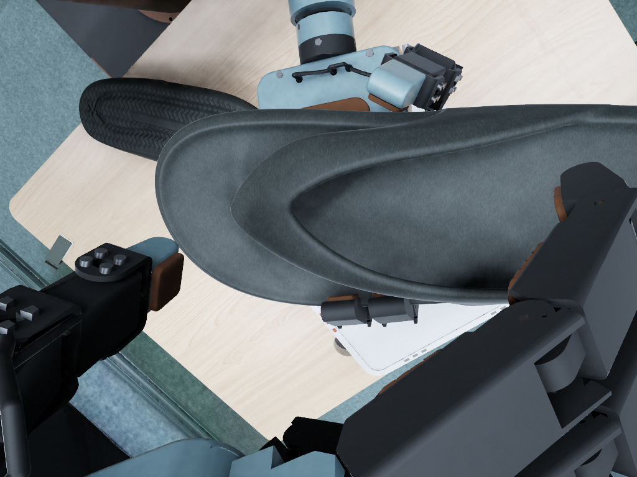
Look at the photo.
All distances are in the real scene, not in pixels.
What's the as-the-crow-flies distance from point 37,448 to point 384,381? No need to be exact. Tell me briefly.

The Euclidean distance from point 37,448 to point 384,381 measures 110 cm.

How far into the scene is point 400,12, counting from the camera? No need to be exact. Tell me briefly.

The distance from the camera to point 400,12 is 59 cm.

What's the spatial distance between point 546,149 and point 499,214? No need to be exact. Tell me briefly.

The distance separating point 546,149 and point 499,214 is roughly 4 cm.

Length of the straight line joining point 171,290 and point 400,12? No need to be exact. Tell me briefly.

Straight-line distance, point 171,290 to point 400,12: 53 cm.

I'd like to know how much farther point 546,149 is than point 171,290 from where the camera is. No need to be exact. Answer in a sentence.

The difference in camera distance, point 546,149 minus point 171,290, is 4 cm.

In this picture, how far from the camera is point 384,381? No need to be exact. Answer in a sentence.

In this image, the depth of point 384,381 is roughly 154 cm.

